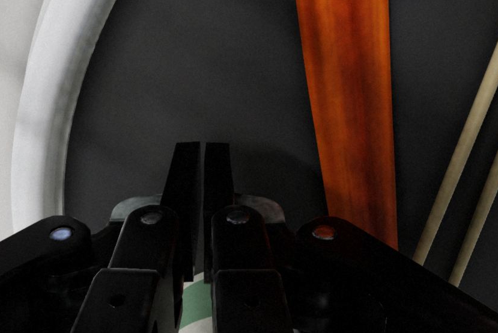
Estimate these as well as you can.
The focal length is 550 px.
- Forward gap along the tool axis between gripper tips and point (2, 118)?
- Point (2, 118): 4.0 cm.
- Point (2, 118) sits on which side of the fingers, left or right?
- For point (2, 118), it's left.
